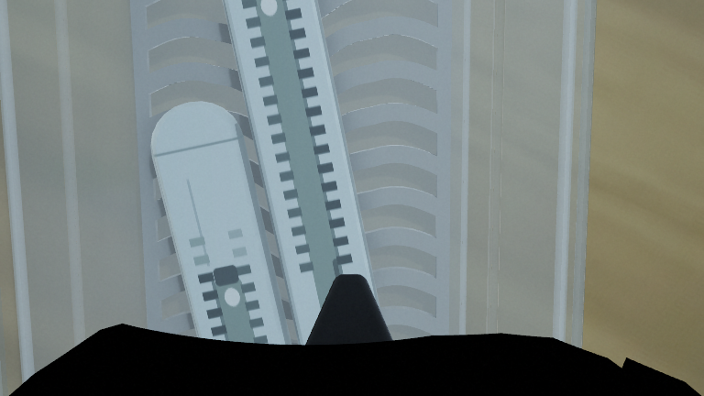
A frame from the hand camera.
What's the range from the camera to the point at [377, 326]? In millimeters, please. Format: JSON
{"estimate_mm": 111}

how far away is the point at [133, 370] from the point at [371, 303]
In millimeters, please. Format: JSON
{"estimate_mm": 101}

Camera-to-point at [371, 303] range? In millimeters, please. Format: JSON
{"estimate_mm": 118}

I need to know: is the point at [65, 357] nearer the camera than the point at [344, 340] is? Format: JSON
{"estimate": true}

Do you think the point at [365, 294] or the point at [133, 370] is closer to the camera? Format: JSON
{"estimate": "point at [133, 370]"}

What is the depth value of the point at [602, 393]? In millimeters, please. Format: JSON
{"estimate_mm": 17}

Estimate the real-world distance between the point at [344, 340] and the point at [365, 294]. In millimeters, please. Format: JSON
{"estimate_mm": 15}

